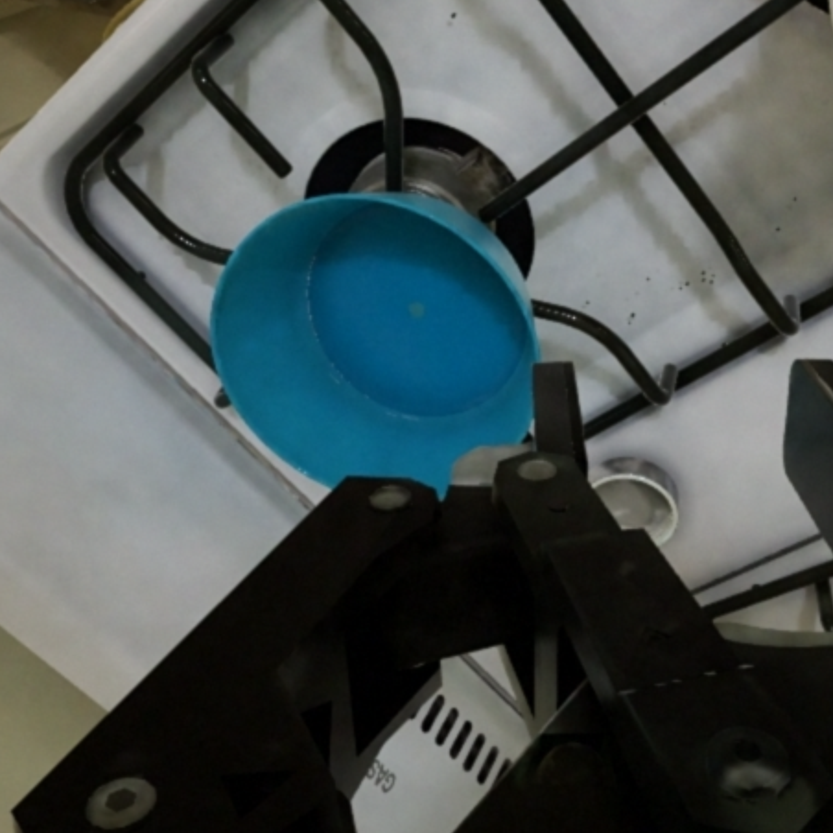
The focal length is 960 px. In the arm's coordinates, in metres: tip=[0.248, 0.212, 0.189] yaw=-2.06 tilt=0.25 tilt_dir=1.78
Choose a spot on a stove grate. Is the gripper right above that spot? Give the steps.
Stove grate: pixel (209, 37)
Spot straight below the gripper: (693, 69)
Error right in the picture ≈ -0.182 m
Error up in the picture ≈ 0.010 m
Picture right, in the arm's axes = (cos(yaw), sin(yaw)) = (cos(-2.06), sin(-2.06)) = (-0.470, -0.883)
Picture up, in the arm's axes = (-sin(yaw), cos(yaw)) = (0.883, -0.470)
Move = error right × picture right + error up × picture up = -0.182 × (-0.470, -0.883) + 0.010 × (0.883, -0.470) = (0.094, 0.156) m
New position = tip + move = (0.248, 0.212) + (0.094, 0.156) = (0.342, 0.368) m
Length of the move = √(0.094² + 0.156²) = 0.182 m
Lined up (within 0.02 m)? 0.182 ≥ 0.02, so no
